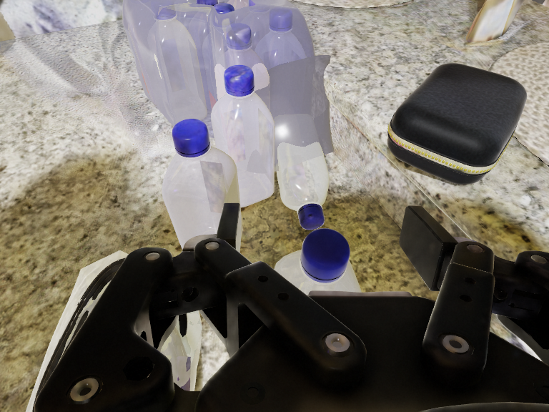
(1) Measure how far the black case at (467,105) sits above or below the gripper's centerline in the wrist view. I need it in millimeters. Just the number. Use signs: + is down.
Solution: -31
(2) Which is the closer one to the gripper tips, pixel (456,209) or pixel (369,210)?
Solution: pixel (456,209)
(3) hmm, the black case at (467,105)... left of my hand or right?
Solution: right
